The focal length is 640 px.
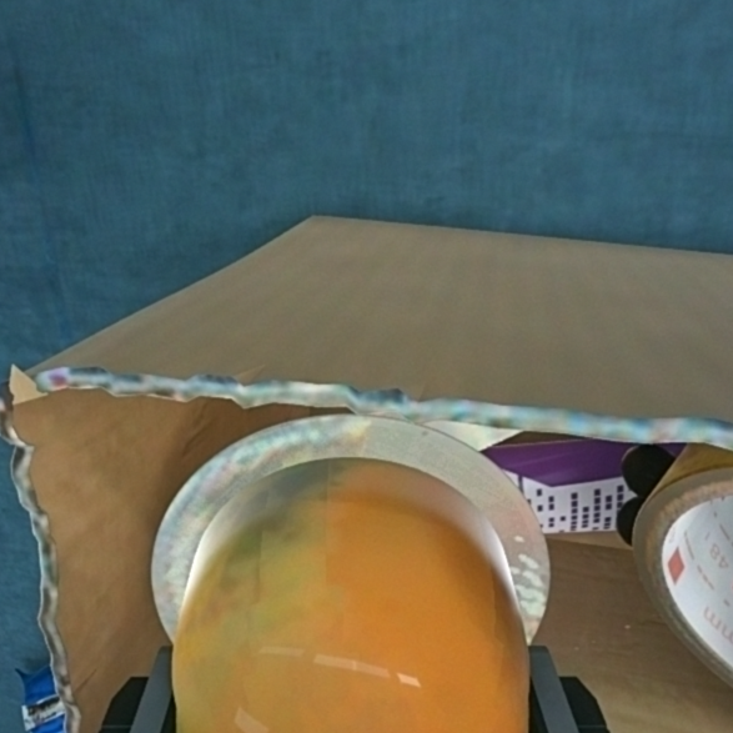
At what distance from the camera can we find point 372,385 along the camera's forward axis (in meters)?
0.094

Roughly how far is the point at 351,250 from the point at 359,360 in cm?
9.8

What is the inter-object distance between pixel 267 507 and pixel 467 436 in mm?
102

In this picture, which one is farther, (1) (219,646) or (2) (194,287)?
(2) (194,287)

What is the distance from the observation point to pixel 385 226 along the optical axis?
230 millimetres

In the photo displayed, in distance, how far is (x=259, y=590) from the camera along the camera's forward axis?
0.345 ft

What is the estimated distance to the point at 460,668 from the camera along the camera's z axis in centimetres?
9.9

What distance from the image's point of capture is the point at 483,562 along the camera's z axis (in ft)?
0.391

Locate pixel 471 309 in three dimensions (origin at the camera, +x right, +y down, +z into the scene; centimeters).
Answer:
(2.3, -1.3, 14.2)

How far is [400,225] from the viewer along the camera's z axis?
0.765ft

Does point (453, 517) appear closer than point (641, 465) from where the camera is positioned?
Yes

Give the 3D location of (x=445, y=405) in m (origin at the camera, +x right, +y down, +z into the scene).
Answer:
(0.011, 0.005, 0.089)

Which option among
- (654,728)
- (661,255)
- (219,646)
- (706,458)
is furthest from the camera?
(661,255)

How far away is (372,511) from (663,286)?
4.18 inches

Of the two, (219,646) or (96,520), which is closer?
(219,646)

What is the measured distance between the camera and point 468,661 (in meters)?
0.100

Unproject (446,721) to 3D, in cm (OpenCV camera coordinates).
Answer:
(1.2, 5.3, 9.5)

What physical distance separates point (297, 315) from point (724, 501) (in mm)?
149

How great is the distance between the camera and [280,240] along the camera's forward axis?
206 mm

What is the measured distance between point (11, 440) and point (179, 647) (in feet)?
0.154

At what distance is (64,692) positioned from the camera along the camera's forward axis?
128mm

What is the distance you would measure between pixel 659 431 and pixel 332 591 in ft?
0.179

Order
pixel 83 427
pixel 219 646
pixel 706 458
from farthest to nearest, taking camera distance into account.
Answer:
pixel 706 458 → pixel 83 427 → pixel 219 646
